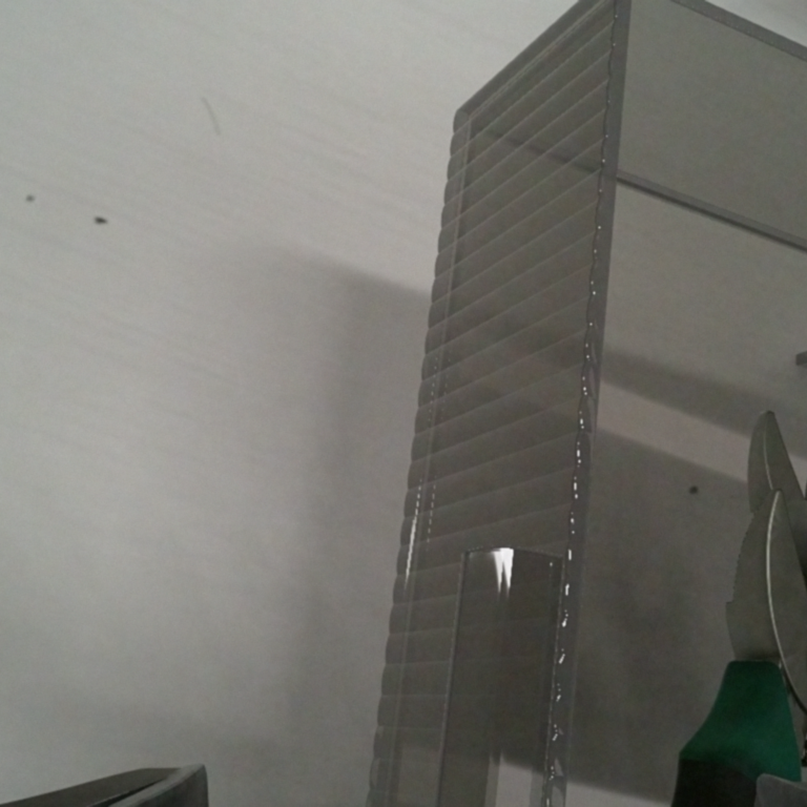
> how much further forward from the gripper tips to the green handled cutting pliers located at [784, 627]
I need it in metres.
0.087
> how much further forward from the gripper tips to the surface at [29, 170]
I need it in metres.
0.168
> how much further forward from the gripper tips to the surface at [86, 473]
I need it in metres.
0.132
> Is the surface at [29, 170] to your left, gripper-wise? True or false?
True
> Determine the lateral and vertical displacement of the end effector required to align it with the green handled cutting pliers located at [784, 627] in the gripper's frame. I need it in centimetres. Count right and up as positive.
(5.4, -6.2)
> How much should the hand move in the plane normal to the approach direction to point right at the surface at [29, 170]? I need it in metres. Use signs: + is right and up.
(-0.081, -0.015)
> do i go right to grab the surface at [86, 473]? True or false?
False
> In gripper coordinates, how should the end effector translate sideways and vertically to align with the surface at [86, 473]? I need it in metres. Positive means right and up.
(-0.067, -0.063)
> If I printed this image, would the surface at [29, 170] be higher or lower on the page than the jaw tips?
Higher
